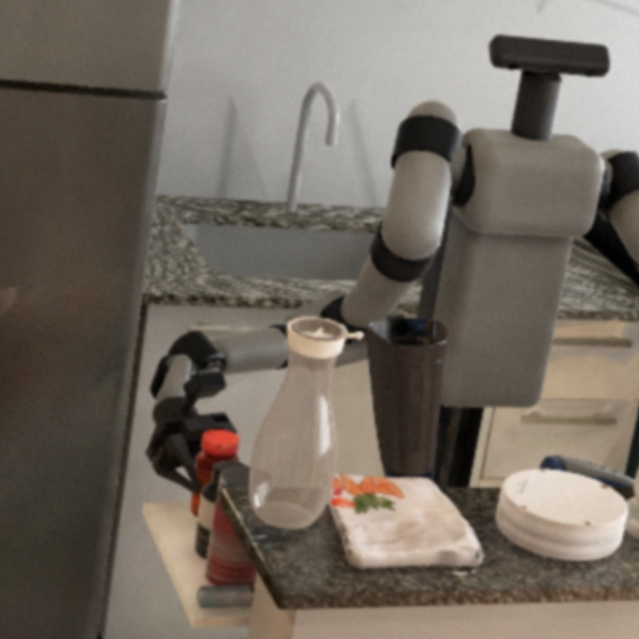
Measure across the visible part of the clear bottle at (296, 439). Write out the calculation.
Actual size ≈ 9.3 cm
Edges: (258, 432), (338, 447)
Size in pixels = √((338 − 258)² + (447 − 432)²) = 81 px
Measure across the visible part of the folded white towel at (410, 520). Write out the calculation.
Actual size ≈ 15.6 cm
Edges: (335, 520), (466, 520)
Size in pixels = 466 − 335 = 131 px
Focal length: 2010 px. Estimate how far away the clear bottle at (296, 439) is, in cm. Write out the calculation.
Distance = focal length × actual size ÷ size in pixels = 2010 × 9.3 ÷ 81 = 230.8 cm
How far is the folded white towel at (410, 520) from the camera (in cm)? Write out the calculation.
Distance = focal length × actual size ÷ size in pixels = 2010 × 15.6 ÷ 131 = 239.4 cm
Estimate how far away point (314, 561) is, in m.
2.266
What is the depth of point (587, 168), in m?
2.846
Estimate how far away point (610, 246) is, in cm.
401.3
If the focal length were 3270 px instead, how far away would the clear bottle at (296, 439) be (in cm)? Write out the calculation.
Distance = focal length × actual size ÷ size in pixels = 3270 × 9.3 ÷ 81 = 375.4 cm
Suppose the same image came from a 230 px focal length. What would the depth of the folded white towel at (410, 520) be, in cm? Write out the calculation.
Distance = focal length × actual size ÷ size in pixels = 230 × 15.6 ÷ 131 = 27.4 cm
